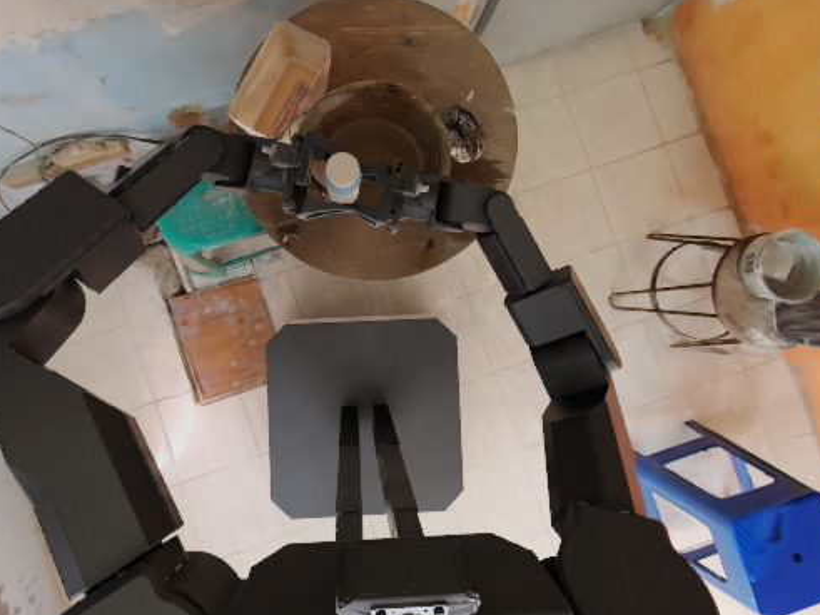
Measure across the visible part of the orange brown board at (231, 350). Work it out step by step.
True size ≈ 38.3 cm
Edges: (212, 287), (243, 387)
Apparent size = √((243 − 212)² + (387 − 287)²) = 105 px
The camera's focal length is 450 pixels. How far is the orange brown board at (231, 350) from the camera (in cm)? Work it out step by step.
Distance = focal length × true size ÷ apparent size = 450 × 38.3 ÷ 105 = 164.1 cm
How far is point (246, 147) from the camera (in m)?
0.609
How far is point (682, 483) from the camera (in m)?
1.382
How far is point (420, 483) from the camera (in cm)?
140.2
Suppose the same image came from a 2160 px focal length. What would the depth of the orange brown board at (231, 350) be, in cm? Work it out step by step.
Distance = focal length × true size ÷ apparent size = 2160 × 38.3 ÷ 105 = 787.9 cm
